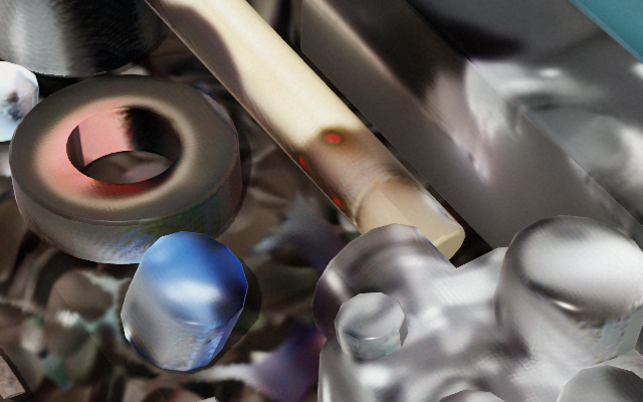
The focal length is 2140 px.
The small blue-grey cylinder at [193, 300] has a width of 1.3 inches.
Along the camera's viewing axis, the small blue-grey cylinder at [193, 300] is 22.8 inches out.
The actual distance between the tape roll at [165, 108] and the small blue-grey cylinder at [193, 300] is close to 3.3 inches.
